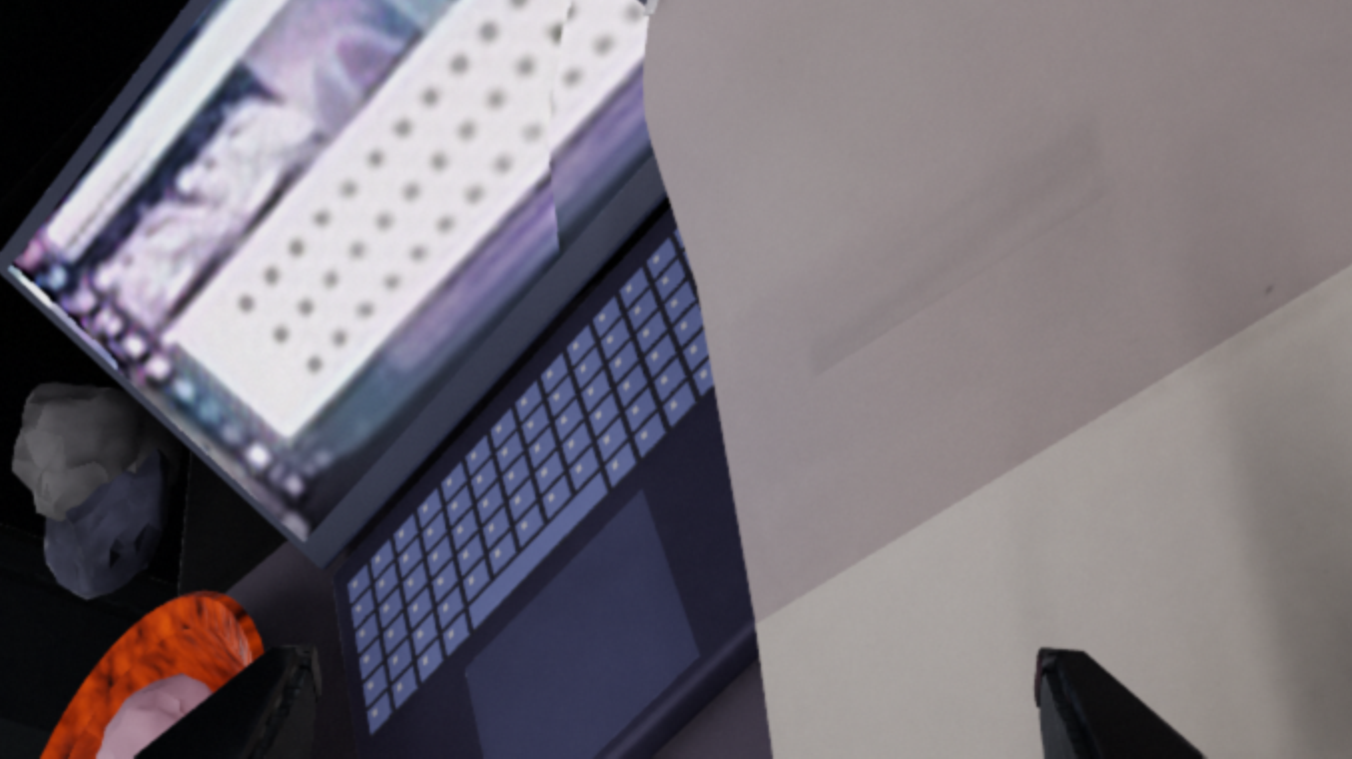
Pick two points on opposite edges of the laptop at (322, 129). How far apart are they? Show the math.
Physical size ≈ 22.4 cm
Endpoints: (185, 4), (543, 331)
Size in the image = √((543 − 185)² + (331 − 4)²) = 485 px
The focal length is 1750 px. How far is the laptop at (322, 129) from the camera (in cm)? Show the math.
Distance = focal length × physical size / size in the image = 1750 × 22.4 / 485 = 80.8 cm
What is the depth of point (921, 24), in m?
0.48
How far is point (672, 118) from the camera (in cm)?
55.0
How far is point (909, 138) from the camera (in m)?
0.46
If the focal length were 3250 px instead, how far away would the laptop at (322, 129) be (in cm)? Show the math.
Distance = focal length × physical size / size in the image = 3250 × 22.4 / 485 = 150.1 cm
